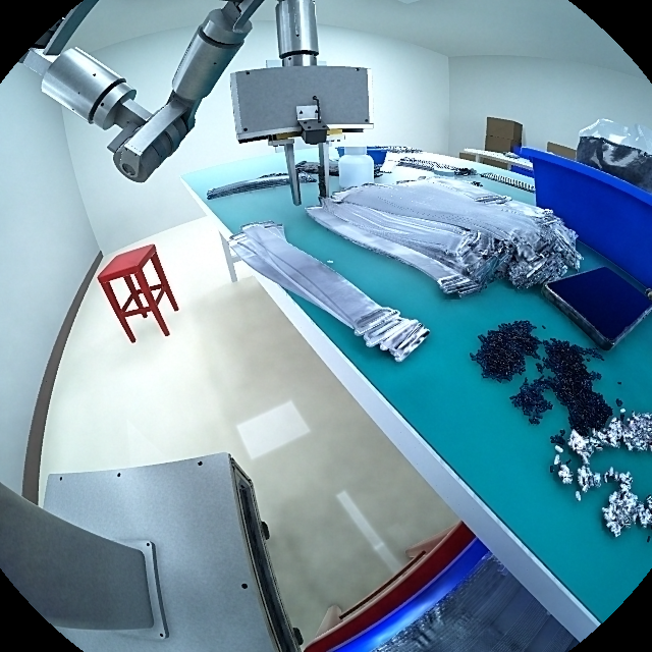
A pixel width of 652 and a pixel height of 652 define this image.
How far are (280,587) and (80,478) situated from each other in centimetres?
58.8

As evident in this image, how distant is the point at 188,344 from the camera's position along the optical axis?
4.409 feet

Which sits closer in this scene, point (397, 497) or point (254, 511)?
point (254, 511)

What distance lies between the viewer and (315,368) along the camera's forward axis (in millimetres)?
1179

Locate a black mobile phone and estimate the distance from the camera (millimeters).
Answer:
[602,318], 143 millimeters

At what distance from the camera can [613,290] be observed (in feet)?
0.561

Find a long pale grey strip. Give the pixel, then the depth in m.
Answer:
(325, 217), 0.317 m

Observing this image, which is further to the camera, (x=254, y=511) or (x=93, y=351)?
(x=93, y=351)

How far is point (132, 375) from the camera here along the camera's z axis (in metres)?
1.185

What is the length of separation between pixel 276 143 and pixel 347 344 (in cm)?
25.3

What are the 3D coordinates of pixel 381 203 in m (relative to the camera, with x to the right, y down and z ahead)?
(0.061, -0.135, 0.283)

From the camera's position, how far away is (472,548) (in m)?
0.155

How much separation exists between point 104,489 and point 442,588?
0.617m

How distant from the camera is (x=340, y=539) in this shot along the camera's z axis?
64.4 centimetres

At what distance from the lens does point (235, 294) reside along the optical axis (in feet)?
5.516

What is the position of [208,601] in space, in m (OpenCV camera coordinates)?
(-0.181, 0.423, 0.252)

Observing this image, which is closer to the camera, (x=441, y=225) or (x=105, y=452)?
(x=441, y=225)

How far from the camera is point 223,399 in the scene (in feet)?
3.504

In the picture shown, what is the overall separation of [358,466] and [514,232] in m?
0.833
